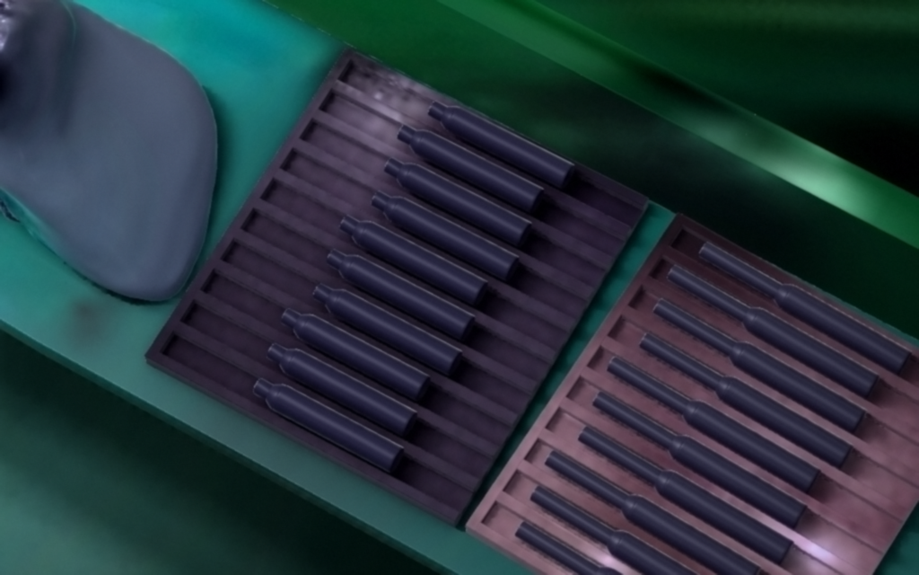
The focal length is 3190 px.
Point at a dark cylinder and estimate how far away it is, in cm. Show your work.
Pixel: (301, 404)
Opposite edges: (255, 384), (399, 461)
Apparent size = √((399 − 255)² + (461 − 384)²) = 163 px
Real size ≈ 15.4 cm
Distance = focal length × real size ÷ apparent size = 3190 × 15.4 ÷ 163 = 301.4 cm
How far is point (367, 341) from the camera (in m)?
2.970
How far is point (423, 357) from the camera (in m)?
2.942
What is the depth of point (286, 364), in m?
2.939
